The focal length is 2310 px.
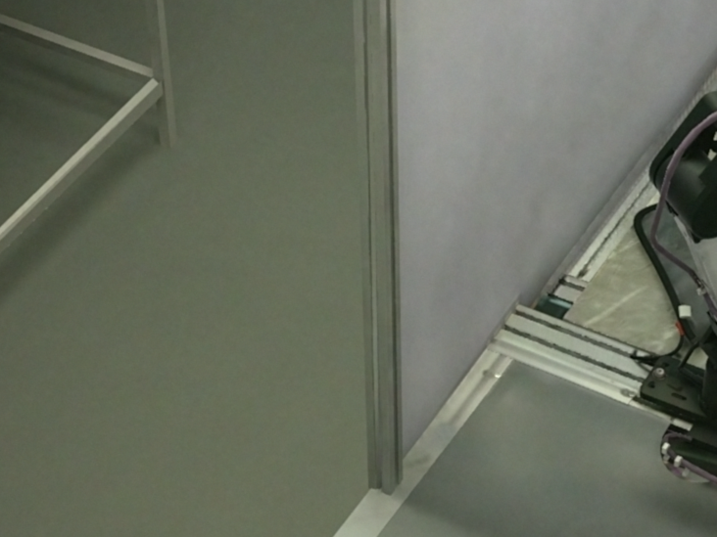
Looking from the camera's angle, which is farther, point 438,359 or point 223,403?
point 223,403

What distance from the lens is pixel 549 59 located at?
259.7 cm

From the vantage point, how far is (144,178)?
415.8cm

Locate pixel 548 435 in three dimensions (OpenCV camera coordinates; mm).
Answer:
(217, 192, 2646)

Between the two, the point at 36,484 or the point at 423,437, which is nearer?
the point at 423,437

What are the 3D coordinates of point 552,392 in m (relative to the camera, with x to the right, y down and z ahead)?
(0.227, 0.145, 2.694)

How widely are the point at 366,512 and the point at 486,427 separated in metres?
0.185

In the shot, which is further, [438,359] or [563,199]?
[563,199]

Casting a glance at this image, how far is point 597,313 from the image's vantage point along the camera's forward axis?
2.794 metres

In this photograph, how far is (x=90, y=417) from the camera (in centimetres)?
373.3

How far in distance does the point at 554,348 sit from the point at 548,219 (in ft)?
0.525

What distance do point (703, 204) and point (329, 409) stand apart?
1.473 m

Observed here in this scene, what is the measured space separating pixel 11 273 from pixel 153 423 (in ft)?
1.467

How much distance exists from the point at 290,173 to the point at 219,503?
2.577ft

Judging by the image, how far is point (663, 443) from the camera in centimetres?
261.0

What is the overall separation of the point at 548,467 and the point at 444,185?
0.376m

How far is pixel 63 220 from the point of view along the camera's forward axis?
4.081m

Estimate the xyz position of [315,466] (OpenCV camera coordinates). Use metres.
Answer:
(-0.067, 0.312, 3.643)

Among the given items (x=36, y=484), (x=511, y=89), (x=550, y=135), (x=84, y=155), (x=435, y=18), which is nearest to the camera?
(x=435, y=18)

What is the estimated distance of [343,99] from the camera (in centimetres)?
430.9

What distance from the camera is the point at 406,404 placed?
257.2cm

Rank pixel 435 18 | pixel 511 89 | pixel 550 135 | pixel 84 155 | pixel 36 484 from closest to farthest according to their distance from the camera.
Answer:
pixel 435 18 < pixel 511 89 < pixel 550 135 < pixel 36 484 < pixel 84 155

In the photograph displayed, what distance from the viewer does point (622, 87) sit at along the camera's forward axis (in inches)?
113.35
